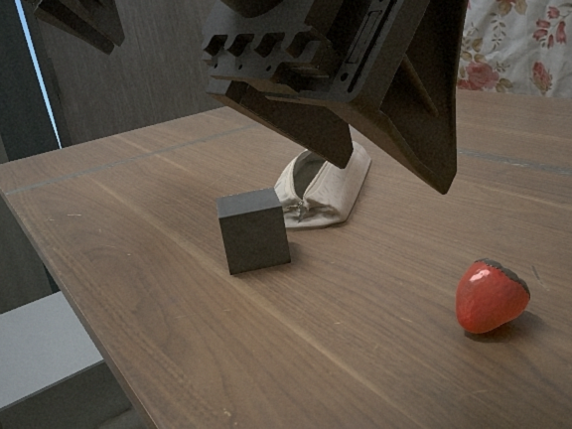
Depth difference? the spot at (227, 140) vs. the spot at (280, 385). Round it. The range offset of the spot at (227, 140) beyond the spot at (280, 385) is 60cm.
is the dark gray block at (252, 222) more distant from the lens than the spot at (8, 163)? No.
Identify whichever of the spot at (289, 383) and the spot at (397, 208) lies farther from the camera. Depth comparison of the spot at (289, 383) and the spot at (397, 208): the farther is the spot at (397, 208).
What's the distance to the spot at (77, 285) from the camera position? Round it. From the look of it, the spot at (77, 285) is 54cm from the camera.
